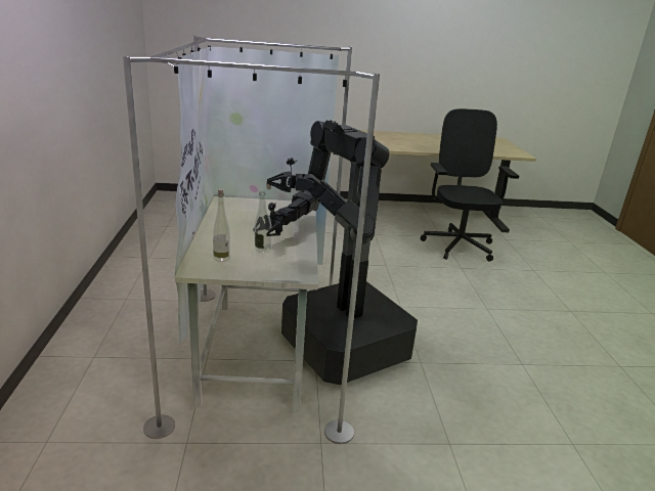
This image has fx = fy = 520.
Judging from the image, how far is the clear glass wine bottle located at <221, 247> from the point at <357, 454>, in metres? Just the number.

1.11

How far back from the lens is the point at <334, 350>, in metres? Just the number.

2.60

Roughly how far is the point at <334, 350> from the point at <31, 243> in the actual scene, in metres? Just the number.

1.65

